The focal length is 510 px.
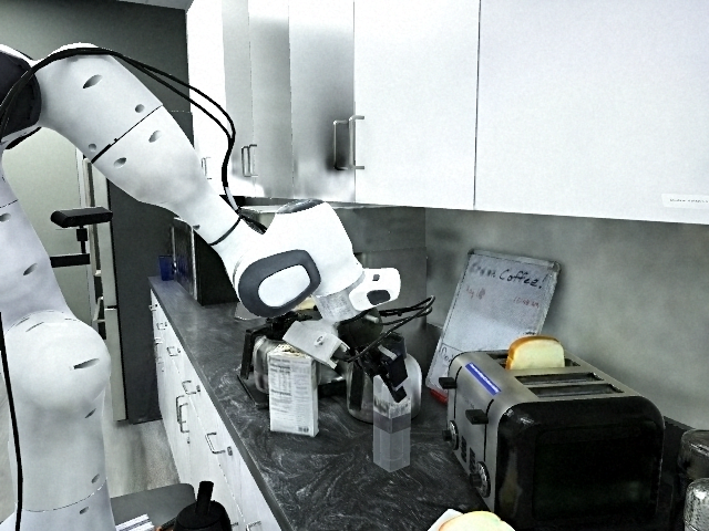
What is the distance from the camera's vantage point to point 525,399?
0.73m

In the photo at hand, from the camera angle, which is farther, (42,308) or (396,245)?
(396,245)

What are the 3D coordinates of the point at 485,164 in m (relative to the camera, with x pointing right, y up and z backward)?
(0.189, 0.146, -0.737)

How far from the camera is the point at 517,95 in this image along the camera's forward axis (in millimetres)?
672

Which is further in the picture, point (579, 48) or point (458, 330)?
point (458, 330)

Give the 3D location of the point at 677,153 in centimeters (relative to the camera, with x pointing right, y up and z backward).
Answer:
(31.2, 10.9, -49.4)

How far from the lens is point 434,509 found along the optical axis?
0.78 m

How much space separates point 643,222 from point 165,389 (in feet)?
7.42

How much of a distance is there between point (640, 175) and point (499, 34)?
0.961ft

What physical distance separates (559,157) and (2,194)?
2.162 feet

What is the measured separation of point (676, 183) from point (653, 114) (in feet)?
0.24

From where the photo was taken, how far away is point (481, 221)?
48.64 inches

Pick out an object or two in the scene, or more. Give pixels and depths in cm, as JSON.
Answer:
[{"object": "cupboard", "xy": [438, 110], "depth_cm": 82.8}, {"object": "translucent rectangular container", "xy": [392, 433], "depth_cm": 82.5}, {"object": "tall rectangular box", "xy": [291, 406], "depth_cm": 101.3}]

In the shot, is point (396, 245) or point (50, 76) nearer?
point (50, 76)

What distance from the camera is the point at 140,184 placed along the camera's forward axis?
0.60 metres

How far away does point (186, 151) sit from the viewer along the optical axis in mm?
622

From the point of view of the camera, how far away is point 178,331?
175.8 centimetres

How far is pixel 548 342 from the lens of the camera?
2.825 feet
